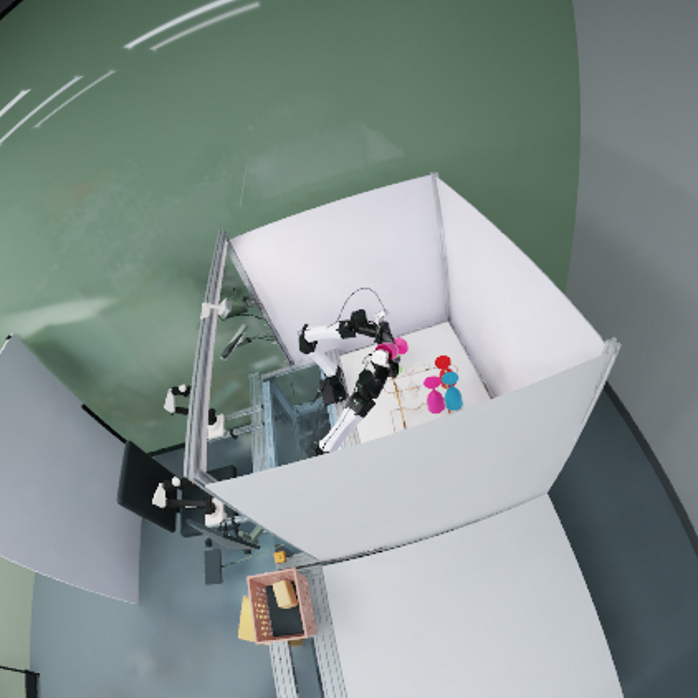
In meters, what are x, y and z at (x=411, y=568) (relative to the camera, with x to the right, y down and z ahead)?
(0.262, 0.909, 1.343)

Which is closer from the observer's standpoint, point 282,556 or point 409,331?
point 282,556

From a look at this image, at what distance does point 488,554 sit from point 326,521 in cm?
74.4

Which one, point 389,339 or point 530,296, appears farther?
point 389,339

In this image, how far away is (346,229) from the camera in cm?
176.6

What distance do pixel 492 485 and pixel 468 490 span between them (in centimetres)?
9.4

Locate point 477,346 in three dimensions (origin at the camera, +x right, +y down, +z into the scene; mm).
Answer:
(696, -16, 1935)

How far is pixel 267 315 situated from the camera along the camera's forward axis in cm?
200.1

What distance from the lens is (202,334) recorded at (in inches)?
43.47

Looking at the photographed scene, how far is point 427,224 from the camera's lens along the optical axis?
181.9cm

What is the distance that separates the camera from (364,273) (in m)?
1.97

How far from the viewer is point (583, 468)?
81.28 inches

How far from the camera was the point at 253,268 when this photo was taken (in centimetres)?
181.8

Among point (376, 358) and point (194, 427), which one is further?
point (376, 358)

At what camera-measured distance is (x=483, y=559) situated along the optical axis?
1285 mm

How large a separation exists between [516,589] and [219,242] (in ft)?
6.41

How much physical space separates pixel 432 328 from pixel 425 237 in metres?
0.59
